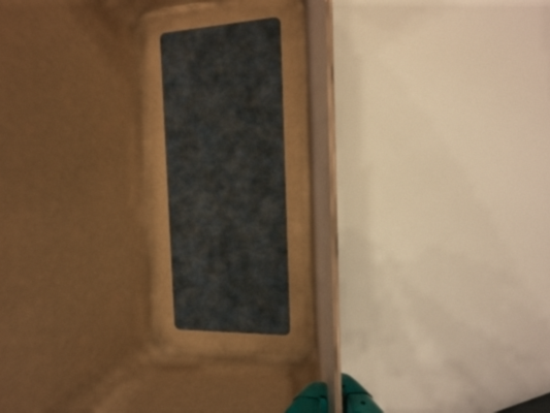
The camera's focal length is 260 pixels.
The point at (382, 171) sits 15.8 cm from the camera.
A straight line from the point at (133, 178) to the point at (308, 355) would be 15.7 cm long.
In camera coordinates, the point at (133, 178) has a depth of 16.9 cm.
